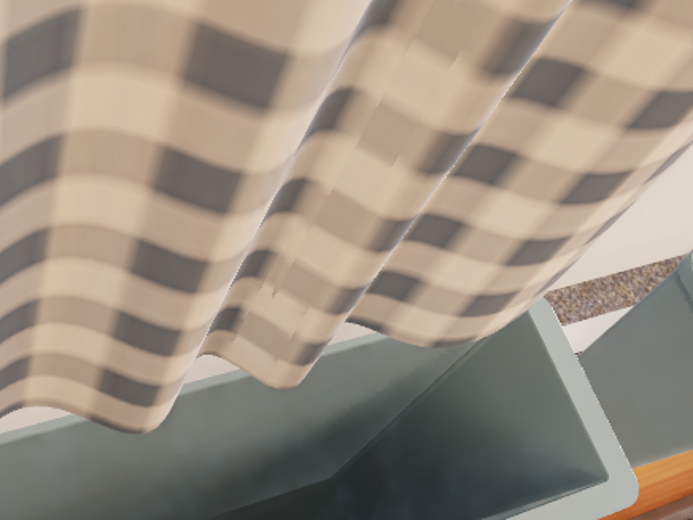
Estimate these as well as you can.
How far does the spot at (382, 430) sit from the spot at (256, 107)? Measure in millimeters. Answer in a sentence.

Measured point to point, the spot at (256, 107) and the spot at (382, 430) are 232 mm apart.

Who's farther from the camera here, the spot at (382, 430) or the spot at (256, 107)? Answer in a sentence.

Given the spot at (382, 430) and the spot at (256, 107), the farther one from the lens is the spot at (382, 430).

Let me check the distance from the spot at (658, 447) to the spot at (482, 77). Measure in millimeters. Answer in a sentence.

Measured point to point, the spot at (658, 447) and the spot at (482, 77) are 231 mm apart.

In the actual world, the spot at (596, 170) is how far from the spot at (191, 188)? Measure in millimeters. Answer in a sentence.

Taking depth into account, the spot at (596, 170) and the spot at (191, 188) are 63 mm apart.

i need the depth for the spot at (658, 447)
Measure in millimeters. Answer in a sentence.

From the viewpoint of this photo, the spot at (658, 447) is 319 mm away.

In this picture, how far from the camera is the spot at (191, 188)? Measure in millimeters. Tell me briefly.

The spot at (191, 188) sits 115 mm from the camera.

